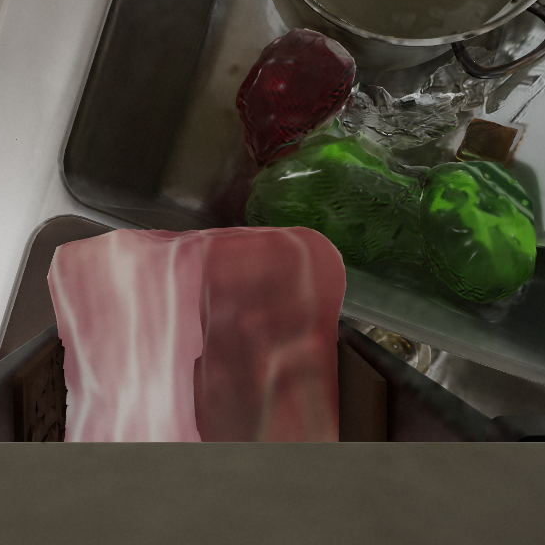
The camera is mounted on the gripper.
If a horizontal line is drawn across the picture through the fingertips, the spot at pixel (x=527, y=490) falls below it.
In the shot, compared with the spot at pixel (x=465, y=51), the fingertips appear lower.
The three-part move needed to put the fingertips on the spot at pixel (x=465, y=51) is 8.4 inches right, 6.6 inches up and 11.8 inches forward.
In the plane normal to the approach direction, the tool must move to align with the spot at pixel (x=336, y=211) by 4.6 inches right and 1.6 inches up.
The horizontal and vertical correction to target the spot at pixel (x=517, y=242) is 9.9 inches right and 0.6 inches up.
